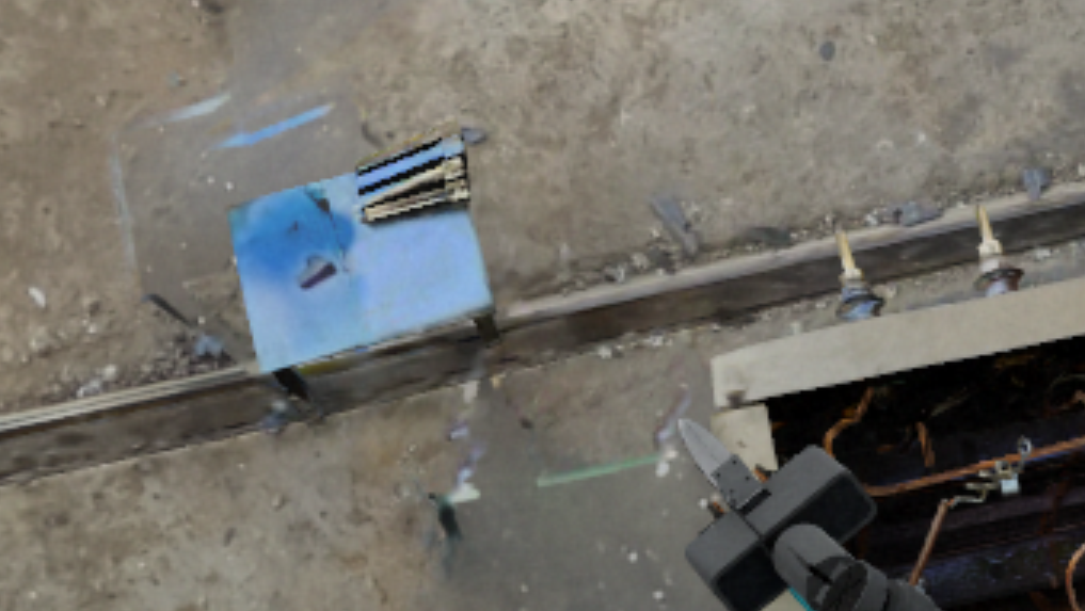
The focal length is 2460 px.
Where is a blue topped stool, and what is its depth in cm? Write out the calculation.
Pixel: (350, 286)
Opposite edges: (250, 322), (483, 249)
Apparent size = sqrt((483 - 250)**2 + (322 - 249)**2) = 244 px
True size ~ 25.6 cm
Depth = focal length * true size / apparent size = 2460 * 25.6 / 244 = 258.1 cm
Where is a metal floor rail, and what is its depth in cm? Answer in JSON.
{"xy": [248, 411], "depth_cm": 275.0}
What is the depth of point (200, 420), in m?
2.748
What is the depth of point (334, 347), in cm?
257.2
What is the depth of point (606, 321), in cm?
276.7
